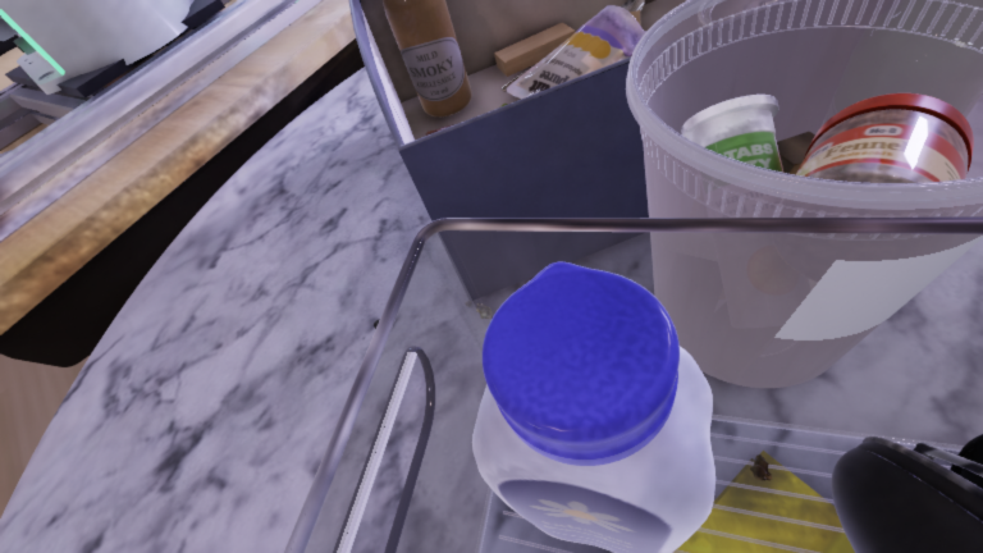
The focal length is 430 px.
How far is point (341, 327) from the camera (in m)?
0.286
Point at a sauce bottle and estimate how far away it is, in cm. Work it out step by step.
Pixel: (437, 96)
Endpoints: (404, 61), (457, 45)
Span in the image = sqrt((457 - 404)^2 + (61 - 45)^2) = 55 px
Actual span ≈ 4.7 cm
Distance = focal length * actual span / span in the image = 430 * 4.7 / 55 = 36.7 cm
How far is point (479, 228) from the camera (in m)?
0.128
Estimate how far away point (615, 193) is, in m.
0.236
